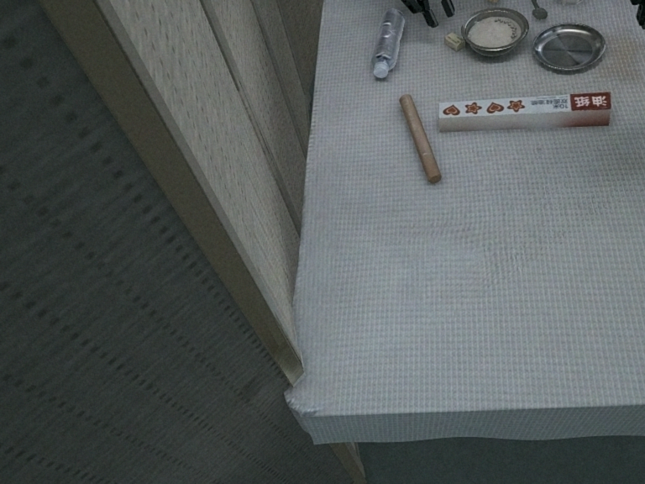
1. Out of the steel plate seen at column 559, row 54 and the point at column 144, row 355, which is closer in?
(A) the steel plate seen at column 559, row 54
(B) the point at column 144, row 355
B
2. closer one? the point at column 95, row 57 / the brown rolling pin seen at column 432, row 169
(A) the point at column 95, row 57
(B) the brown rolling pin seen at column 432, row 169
A
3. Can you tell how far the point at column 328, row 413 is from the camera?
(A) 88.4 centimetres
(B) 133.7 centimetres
A
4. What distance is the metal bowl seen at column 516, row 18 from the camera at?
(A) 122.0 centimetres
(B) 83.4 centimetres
A
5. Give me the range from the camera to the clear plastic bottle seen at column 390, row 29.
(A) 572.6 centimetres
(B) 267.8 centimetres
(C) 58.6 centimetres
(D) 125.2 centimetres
D
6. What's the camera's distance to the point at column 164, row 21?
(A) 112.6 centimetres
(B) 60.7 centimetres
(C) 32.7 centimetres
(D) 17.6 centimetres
B
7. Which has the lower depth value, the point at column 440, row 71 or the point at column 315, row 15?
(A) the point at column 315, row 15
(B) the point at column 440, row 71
B
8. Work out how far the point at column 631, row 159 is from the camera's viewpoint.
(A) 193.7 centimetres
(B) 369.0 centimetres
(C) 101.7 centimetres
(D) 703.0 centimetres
C
